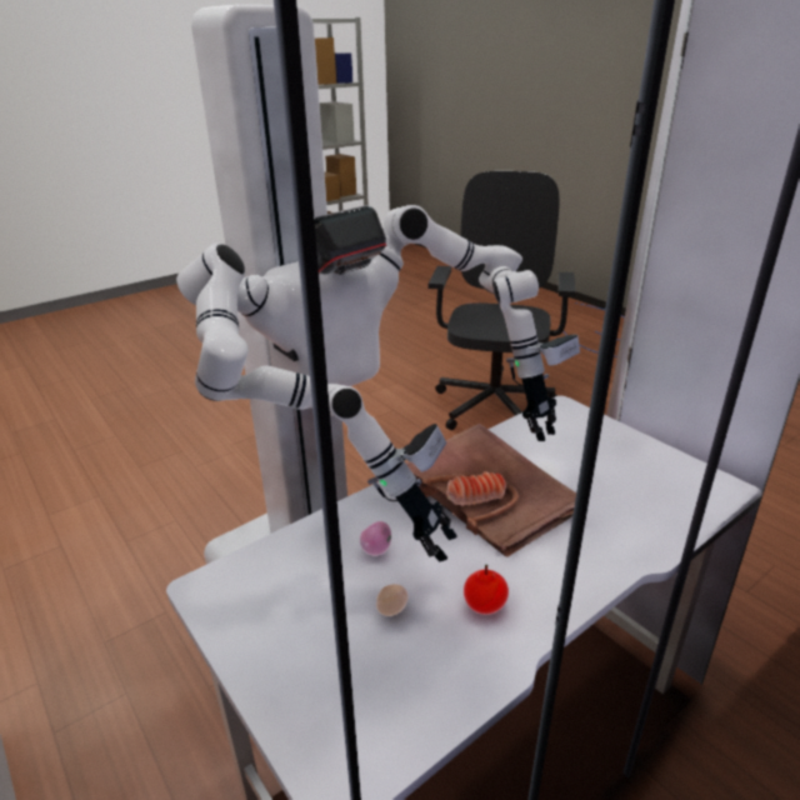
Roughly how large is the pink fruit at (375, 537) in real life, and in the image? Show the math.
Actual size ≈ 6.7 cm
Edges: (375, 522), (375, 556)
Size in pixels = 556 - 522 = 34 px
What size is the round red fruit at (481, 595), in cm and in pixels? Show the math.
Actual size ≈ 8.0 cm
Edges: (470, 607), (501, 576)
Size in pixels = √((501 - 470)² + (607 - 576)²) = 44 px
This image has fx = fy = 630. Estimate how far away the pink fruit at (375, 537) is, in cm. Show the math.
Depth = focal length · actual size / size in pixels = 630 · 6.7 / 34 = 124.1 cm
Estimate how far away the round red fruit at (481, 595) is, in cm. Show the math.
Depth = focal length · actual size / size in pixels = 630 · 8.0 / 44 = 114.5 cm
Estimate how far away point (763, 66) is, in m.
1.206
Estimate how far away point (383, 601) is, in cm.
114.1
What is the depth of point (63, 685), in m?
1.894
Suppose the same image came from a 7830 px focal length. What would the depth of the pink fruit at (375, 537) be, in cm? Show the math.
Depth = focal length · actual size / size in pixels = 7830 · 6.7 / 34 = 1543.0 cm
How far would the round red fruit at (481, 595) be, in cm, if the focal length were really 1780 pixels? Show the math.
Depth = focal length · actual size / size in pixels = 1780 · 8.0 / 44 = 323.6 cm
